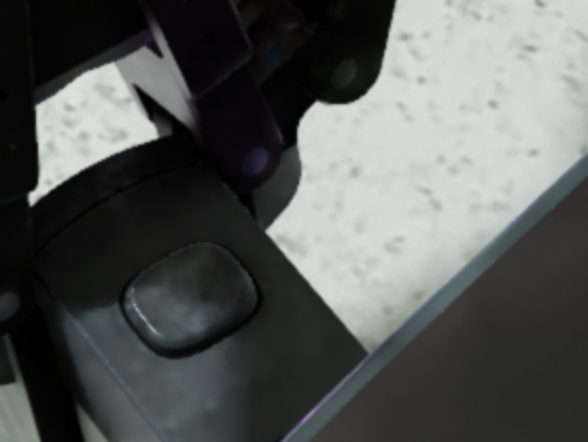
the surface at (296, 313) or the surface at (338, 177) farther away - the surface at (338, 177)
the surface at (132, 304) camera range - 0.307 m
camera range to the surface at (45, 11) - 0.290 m
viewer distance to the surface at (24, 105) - 0.287 m
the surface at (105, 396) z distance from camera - 0.312 m
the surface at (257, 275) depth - 0.313 m
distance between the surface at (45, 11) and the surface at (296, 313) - 0.059 m
